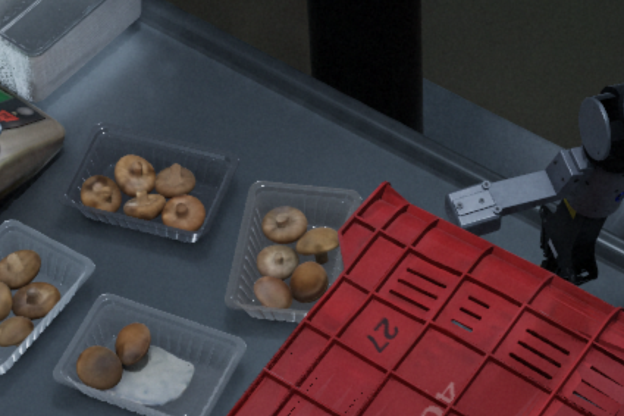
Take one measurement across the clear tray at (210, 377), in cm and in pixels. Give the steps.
Physical size ≈ 16.7 cm
Edges: (74, 335), (224, 388)
Size in the image = √((224 - 74)² + (388 - 335)²) = 159 px
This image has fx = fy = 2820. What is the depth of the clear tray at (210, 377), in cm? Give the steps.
Depth = focal length × physical size / size in the image = 2820 × 16.7 / 159 = 296.2 cm
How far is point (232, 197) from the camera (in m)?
2.99
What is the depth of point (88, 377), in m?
2.82
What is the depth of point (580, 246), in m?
2.71
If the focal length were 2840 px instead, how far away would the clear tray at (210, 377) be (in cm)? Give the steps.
Depth = focal length × physical size / size in the image = 2840 × 16.7 / 159 = 298.3 cm
